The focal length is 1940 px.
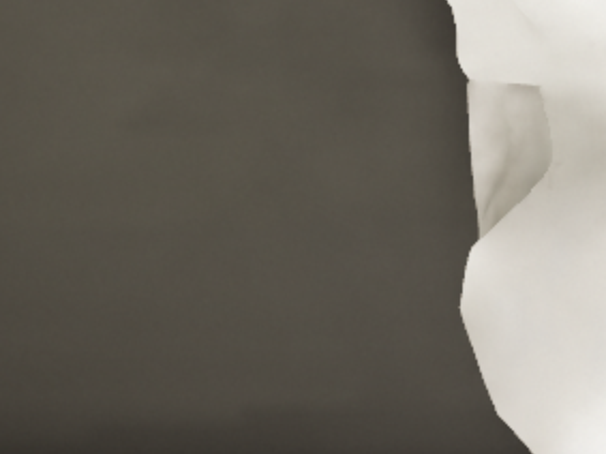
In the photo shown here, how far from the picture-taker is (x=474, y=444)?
430 millimetres

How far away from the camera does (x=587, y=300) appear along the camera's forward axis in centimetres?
29.9

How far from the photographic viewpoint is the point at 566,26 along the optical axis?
302mm

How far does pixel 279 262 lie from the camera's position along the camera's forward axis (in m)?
0.405

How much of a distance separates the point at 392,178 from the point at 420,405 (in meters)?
0.066

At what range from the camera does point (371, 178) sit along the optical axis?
1.257 ft

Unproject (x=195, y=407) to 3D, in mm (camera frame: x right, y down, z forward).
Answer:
(-24, 41, 444)

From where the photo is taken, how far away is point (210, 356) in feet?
1.412

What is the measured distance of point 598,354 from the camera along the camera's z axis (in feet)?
0.977

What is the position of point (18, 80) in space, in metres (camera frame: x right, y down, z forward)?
(-0.057, -0.029, 0.388)

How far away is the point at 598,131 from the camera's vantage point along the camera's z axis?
306 mm

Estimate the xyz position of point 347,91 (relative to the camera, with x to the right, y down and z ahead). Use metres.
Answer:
(0.009, -0.026, 0.369)

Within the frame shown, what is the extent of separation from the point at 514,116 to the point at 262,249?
0.080 m

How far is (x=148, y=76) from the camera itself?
379mm
